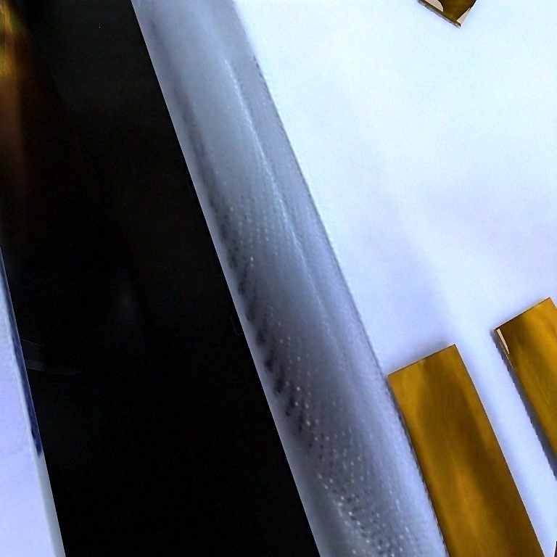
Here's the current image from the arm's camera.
Operator: The yellow fabric strip at x=479, y=467 — depth?
Robot: 16.5cm
Operator: The point at x=471, y=461 — depth?
Robot: 16.6cm
Operator: Estimate how far from the lens the point at x=345, y=273 is.
Robot: 18.4cm
Operator: Hey, which is nearer the camera, the point at x=433, y=434 or the point at x=146, y=494?
Robot: The point at x=433, y=434
Operator: From the camera, how far is the point at x=308, y=471?
Robot: 17.6cm
Operator: Is the point at x=520, y=133 less than 50cm out from the lens? Answer yes or no.
Robot: Yes
Operator: The point at x=19, y=538 — depth?
Robot: 40.0cm
